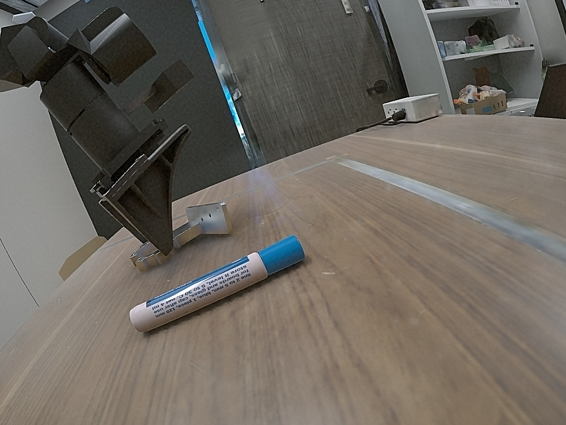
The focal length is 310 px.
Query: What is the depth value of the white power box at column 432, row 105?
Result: roughly 531 millimetres
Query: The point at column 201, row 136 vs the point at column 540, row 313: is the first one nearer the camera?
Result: nope
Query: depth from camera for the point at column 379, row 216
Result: roughly 217 millimetres
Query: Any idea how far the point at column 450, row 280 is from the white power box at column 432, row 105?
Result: roughly 521 millimetres
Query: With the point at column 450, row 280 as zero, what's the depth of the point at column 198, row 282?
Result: roughly 54 millimetres
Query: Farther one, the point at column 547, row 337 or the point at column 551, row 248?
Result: the point at column 551, row 248
